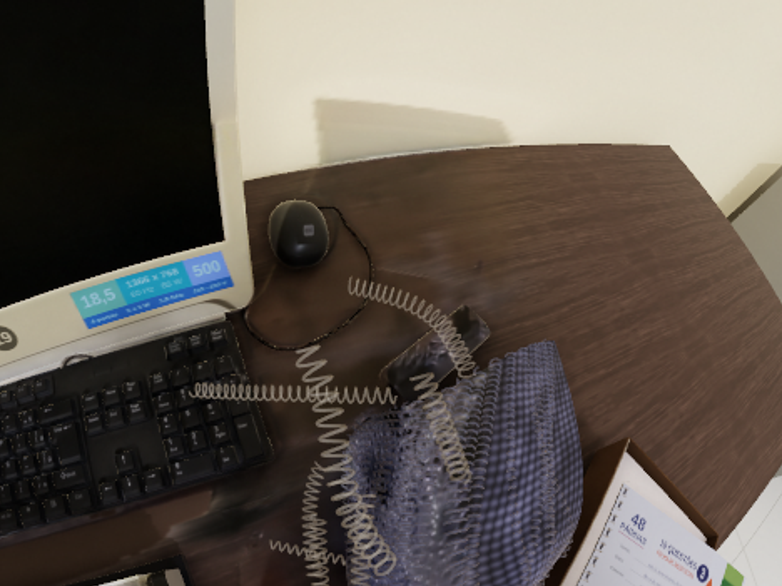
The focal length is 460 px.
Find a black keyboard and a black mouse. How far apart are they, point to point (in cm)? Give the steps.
Black keyboard: at (12, 451), depth: about 27.5 cm
Black mouse: at (301, 237), depth: about 41.9 cm
Offset in the image plane: about 28.8 cm
Depth offset = 41.9 - 27.5 = 14.4 cm
Total distance = sqrt(offset in the image plane^2 + depth offset^2) = sqrt(28.8^2 + 14.4^2) = 32.2 cm
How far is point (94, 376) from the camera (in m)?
0.327
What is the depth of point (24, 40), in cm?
15.9
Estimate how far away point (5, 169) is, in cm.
20.4
